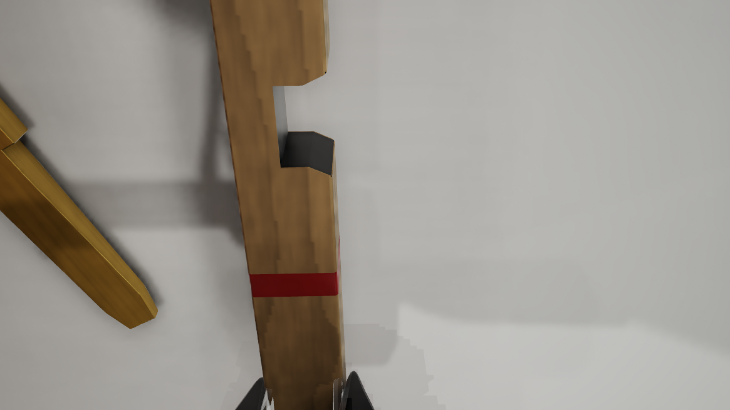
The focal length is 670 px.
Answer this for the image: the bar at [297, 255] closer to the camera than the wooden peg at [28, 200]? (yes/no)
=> Yes.
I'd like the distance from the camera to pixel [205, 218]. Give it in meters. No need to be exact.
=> About 0.14 m.
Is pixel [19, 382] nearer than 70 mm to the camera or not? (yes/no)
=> No.
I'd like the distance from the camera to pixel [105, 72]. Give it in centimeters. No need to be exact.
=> About 12 cm.
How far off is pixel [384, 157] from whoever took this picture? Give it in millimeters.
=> About 130 mm.
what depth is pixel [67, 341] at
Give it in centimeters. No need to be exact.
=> About 15 cm.
